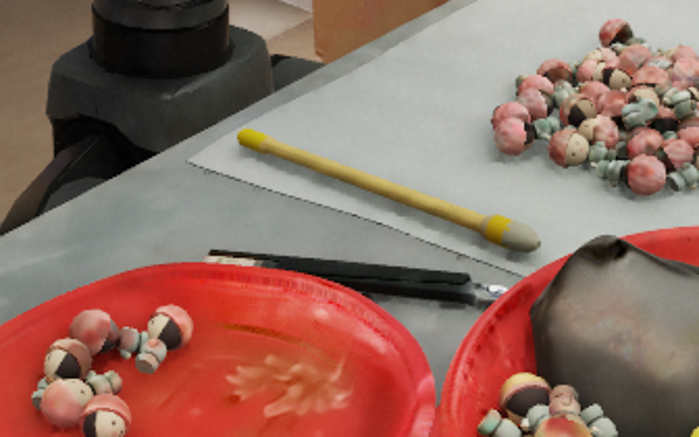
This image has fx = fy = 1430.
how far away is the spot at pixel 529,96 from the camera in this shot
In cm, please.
75.2 centimeters
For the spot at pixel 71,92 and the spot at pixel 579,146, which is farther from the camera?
the spot at pixel 71,92
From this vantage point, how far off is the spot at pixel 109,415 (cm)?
51.9 centimeters
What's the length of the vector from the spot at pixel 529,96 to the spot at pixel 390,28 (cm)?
73.6 centimeters
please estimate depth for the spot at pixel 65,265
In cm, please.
65.3 centimeters
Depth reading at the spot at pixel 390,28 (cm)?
147.5 centimeters
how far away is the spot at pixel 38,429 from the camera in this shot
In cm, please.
53.8 centimeters
